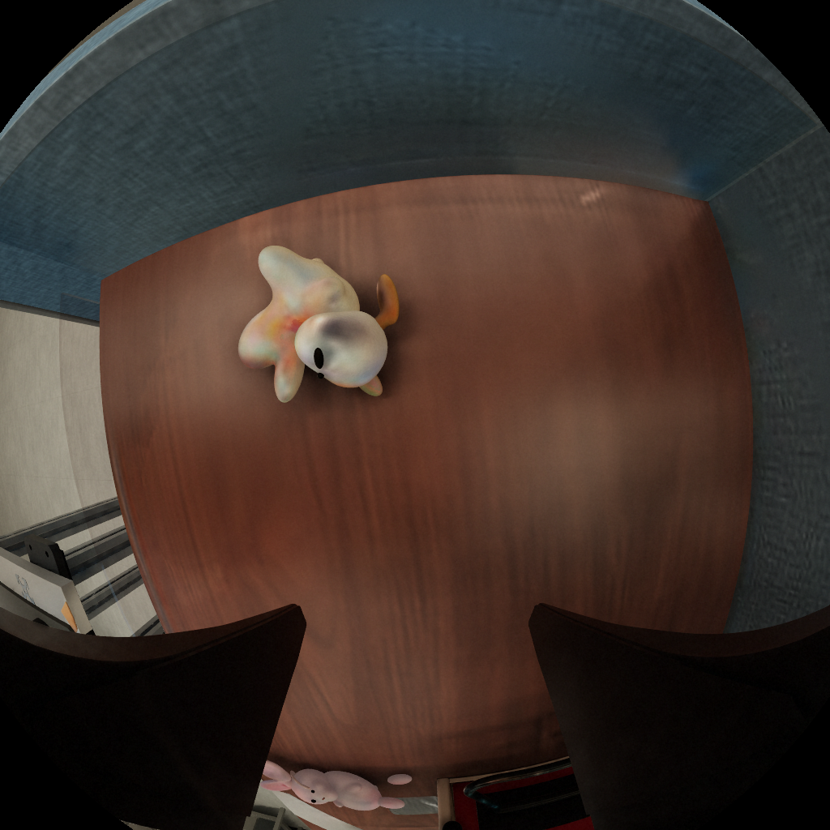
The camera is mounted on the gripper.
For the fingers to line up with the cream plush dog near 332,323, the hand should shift 2.9 cm left.
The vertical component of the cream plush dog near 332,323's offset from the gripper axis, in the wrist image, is 8.2 cm up.
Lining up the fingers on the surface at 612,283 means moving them 9.6 cm right and 10.2 cm up.
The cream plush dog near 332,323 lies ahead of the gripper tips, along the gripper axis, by 5.3 cm.
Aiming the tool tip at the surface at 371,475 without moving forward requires 2.0 cm left and 1.6 cm up.
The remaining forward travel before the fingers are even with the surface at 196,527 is 5.2 cm.
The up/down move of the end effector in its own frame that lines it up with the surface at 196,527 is 1.5 cm down.
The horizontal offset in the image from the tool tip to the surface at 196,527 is 11.6 cm left.
